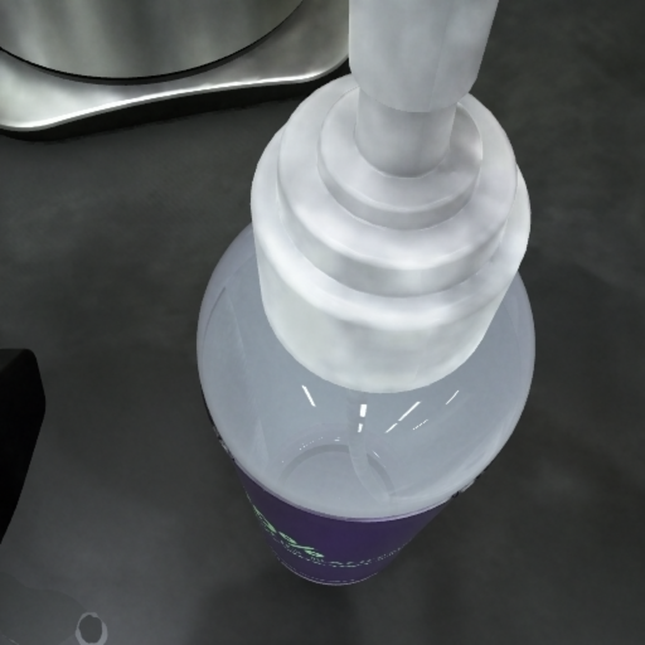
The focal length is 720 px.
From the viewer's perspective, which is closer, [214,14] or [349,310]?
[349,310]

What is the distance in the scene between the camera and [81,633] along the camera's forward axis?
0.211 metres

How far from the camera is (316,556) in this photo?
14.9 centimetres

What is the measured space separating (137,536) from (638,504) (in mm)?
158

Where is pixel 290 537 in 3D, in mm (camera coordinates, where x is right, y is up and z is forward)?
(-6, -41, 138)

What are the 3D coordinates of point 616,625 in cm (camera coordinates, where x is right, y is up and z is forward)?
(8.8, -9.0, 21.4)

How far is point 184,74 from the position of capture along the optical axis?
0.892ft

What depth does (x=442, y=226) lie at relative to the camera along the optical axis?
0.059 meters

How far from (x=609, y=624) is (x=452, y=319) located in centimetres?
19.1

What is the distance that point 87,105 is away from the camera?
0.889ft

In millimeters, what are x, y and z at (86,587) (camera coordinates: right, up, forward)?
(-71, -80, 216)

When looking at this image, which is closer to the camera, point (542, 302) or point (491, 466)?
point (491, 466)

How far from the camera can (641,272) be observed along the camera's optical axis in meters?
0.262

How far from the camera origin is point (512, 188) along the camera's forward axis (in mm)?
61

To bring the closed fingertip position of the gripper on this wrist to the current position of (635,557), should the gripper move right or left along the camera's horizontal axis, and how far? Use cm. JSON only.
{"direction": "right", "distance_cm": 9.2}

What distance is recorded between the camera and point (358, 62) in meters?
0.049

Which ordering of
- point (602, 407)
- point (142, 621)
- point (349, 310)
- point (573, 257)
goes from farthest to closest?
point (573, 257) > point (602, 407) > point (142, 621) > point (349, 310)

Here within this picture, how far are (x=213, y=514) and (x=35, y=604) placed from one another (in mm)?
58

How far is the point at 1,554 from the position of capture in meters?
0.220

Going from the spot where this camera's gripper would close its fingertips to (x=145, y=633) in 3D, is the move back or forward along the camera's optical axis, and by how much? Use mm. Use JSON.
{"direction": "forward", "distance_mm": 111}

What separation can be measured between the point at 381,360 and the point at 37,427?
0.055 metres

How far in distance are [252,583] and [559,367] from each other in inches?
4.91

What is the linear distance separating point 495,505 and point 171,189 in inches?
6.44

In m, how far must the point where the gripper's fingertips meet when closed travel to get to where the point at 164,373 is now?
0.155

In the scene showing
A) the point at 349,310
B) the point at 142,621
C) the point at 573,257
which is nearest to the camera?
the point at 349,310

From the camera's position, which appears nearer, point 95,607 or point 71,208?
point 95,607

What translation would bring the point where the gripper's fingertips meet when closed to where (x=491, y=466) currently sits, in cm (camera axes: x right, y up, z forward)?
(5.1, -3.8, 13.2)
